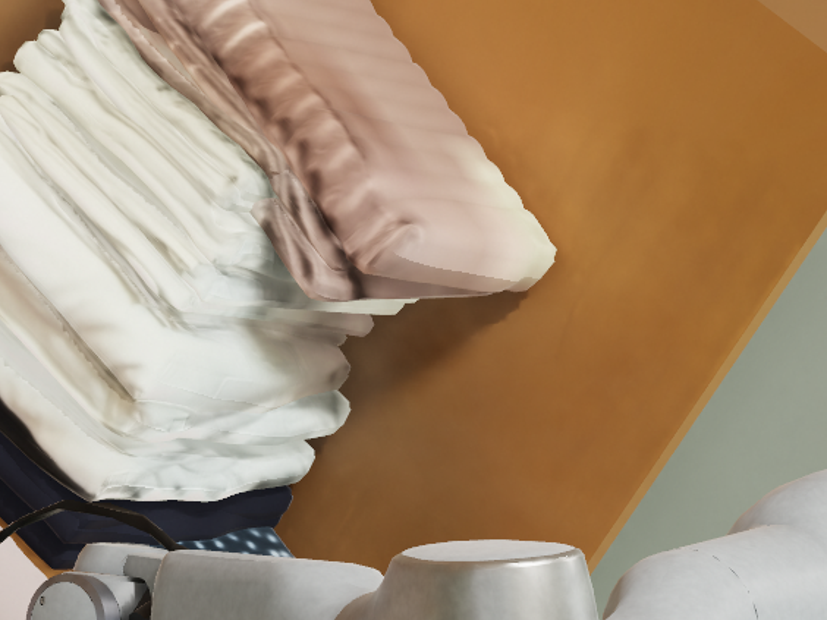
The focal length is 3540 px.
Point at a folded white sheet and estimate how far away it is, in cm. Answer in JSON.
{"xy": [197, 224], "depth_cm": 265.0}
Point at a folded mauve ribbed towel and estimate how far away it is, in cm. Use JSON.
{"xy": [354, 100], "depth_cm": 268.3}
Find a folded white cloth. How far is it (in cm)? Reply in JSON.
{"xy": [151, 85], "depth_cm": 270.7}
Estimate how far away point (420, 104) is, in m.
2.774
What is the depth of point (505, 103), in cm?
282.6
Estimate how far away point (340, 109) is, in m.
2.661
